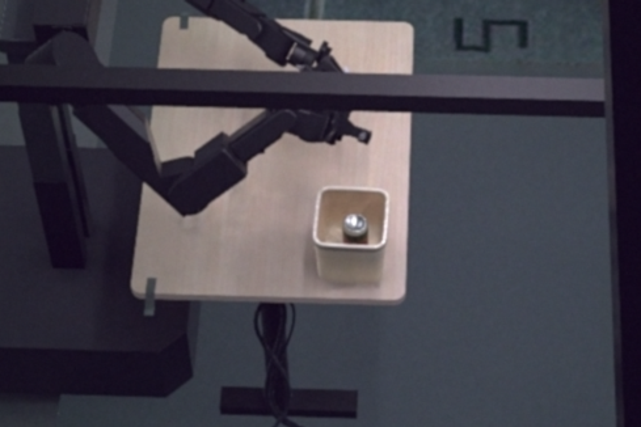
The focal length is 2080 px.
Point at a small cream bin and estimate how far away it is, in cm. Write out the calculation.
Pixel: (362, 201)
Endpoints: (347, 282), (353, 187)
Apparent size = √((353 - 347)² + (282 - 187)²) = 95 px
True size ≈ 21.0 cm
Depth = focal length · true size / apparent size = 2080 · 21.0 / 95 = 459.8 cm
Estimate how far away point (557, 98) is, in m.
2.975
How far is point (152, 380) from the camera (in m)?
5.010
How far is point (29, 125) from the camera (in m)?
4.593
